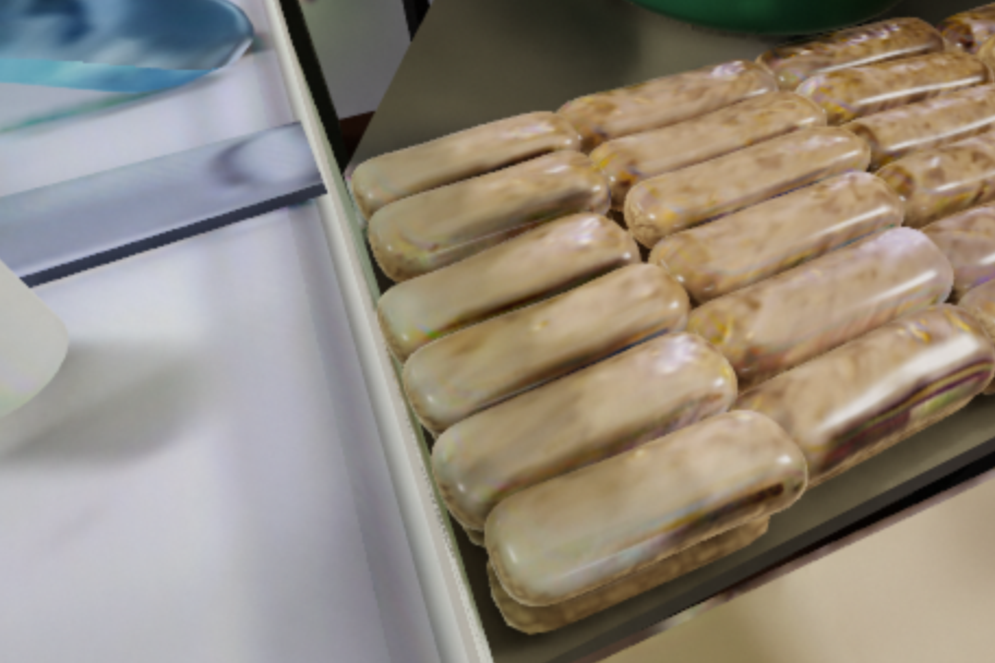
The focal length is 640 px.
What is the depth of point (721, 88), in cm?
42.7
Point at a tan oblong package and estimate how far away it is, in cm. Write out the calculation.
Pixel: (559, 439)
Edge pixels: (438, 491), (721, 354)
Size in pixels = √((721 − 438)² + (491 − 354)²) = 314 px
Physical size ≈ 14.3 cm
Distance from the camera = focal length × physical size / size in pixels = 640 × 14.3 / 314 = 29.1 cm
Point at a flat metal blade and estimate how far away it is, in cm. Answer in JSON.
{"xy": [118, 203], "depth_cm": 17.8}
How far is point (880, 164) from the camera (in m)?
0.39
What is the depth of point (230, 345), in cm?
15.4
